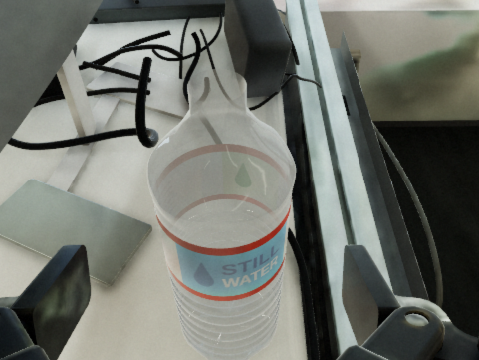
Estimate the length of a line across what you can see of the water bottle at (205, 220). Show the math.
Real size ≈ 6.1 cm
Edge pixels: (159, 231), (291, 201)
Size in pixels = √((291 - 159)² + (231 - 201)²) = 135 px
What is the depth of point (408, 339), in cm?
9.6
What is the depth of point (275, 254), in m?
0.21
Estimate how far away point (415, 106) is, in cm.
156.9
